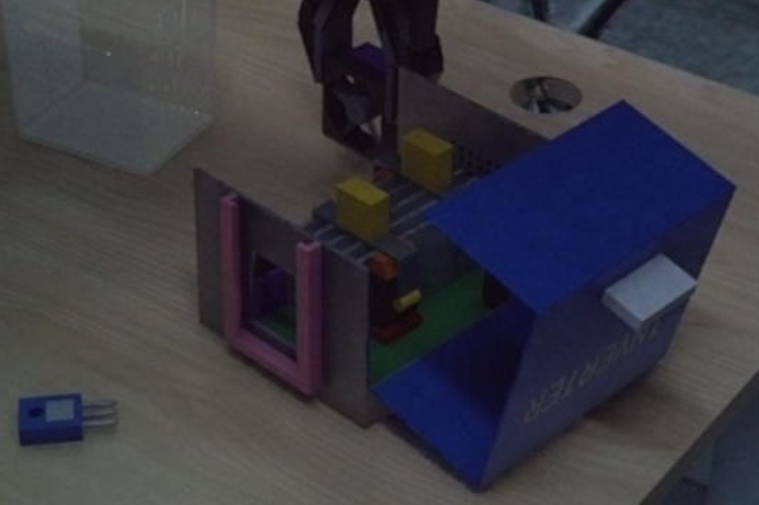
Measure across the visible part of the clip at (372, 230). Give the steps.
Physical size ≈ 6.3 cm
Edges: (337, 192), (417, 279)
Size in pixels = √((417 − 337)² + (279 − 192)²) = 118 px
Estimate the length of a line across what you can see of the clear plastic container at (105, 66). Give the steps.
Physical size ≈ 12.9 cm
Edges: (2, 45), (214, 50)
Size in pixels = √((214 − 2)² + (50 − 45)²) = 212 px
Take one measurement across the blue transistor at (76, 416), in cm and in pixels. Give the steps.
Physical size ≈ 5.0 cm
Edges: (18, 422), (117, 413)
Size in pixels = √((117 − 18)² + (422 − 413)²) = 99 px
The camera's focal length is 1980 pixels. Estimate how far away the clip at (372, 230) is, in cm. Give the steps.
Depth = focal length × physical size / size in pixels = 1980 × 6.3 / 118 = 105.7 cm
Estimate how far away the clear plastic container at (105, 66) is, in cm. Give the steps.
Depth = focal length × physical size / size in pixels = 1980 × 12.9 / 212 = 120.5 cm
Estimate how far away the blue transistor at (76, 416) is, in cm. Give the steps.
Depth = focal length × physical size / size in pixels = 1980 × 5.0 / 99 = 100.0 cm
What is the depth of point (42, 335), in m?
1.08
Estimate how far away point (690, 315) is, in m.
1.12
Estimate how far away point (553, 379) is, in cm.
96.6
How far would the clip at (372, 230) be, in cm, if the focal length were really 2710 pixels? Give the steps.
Depth = focal length × physical size / size in pixels = 2710 × 6.3 / 118 = 144.7 cm
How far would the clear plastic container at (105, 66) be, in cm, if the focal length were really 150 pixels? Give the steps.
Depth = focal length × physical size / size in pixels = 150 × 12.9 / 212 = 9.1 cm
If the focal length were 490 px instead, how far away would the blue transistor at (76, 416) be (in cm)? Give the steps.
Depth = focal length × physical size / size in pixels = 490 × 5.0 / 99 = 24.7 cm
